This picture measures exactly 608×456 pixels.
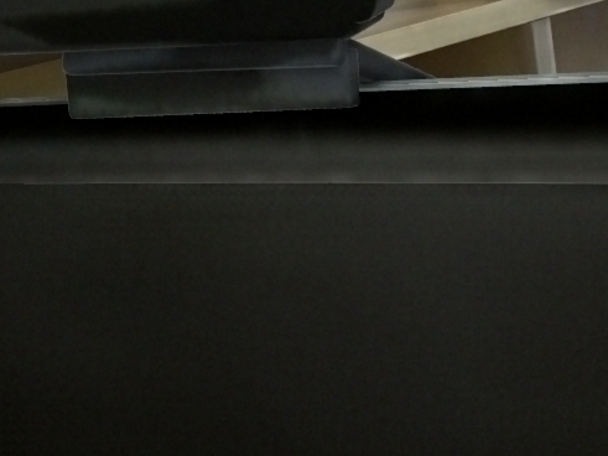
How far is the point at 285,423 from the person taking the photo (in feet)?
0.697

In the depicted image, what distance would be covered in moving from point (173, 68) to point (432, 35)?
43.6cm

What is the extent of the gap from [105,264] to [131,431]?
36mm

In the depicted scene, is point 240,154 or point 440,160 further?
point 240,154

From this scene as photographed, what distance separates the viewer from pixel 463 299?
0.611 feet

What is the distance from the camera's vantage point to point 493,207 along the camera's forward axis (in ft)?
0.588

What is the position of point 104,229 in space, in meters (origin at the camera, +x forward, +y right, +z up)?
(0.222, -0.039, 0.000)

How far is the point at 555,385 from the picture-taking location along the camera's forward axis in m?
0.181

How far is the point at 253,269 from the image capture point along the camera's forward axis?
0.207 metres

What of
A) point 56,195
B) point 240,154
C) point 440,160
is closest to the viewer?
point 440,160

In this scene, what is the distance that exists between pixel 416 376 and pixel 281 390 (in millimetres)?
29

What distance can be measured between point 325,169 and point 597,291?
51 millimetres

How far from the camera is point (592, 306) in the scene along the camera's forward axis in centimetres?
17.4

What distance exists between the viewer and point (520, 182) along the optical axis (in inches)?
6.85

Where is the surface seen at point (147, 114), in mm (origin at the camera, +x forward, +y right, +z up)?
(204, -28, 21)

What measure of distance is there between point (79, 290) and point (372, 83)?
78 millimetres

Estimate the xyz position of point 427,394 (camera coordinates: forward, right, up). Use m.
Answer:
(0.195, 0.022, -0.029)

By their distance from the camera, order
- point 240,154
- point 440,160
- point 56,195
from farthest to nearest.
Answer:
point 56,195 → point 240,154 → point 440,160

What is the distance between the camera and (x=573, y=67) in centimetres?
98.0

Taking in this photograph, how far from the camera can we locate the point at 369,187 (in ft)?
0.625

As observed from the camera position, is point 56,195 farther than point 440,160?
Yes
